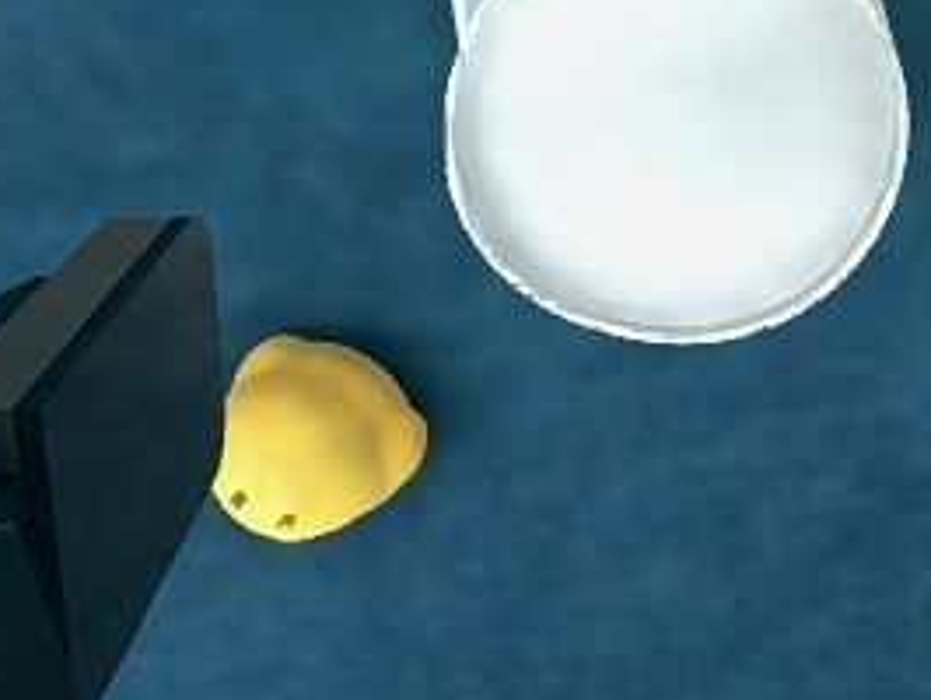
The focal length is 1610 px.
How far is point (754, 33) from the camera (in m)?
0.182
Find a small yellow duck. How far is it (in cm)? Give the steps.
Position in the image: (306, 474)
Edges: (304, 538), (339, 346)
Apparent span = sqrt((339 - 304)^2 + (538 - 346)^2) = 195 px
Physical span ≈ 3.2 cm
Depth = focal length * physical span / apparent span = 1610 * 3.2 / 195 = 26.4 cm
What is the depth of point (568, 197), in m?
0.188
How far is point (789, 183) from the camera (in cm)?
18.8
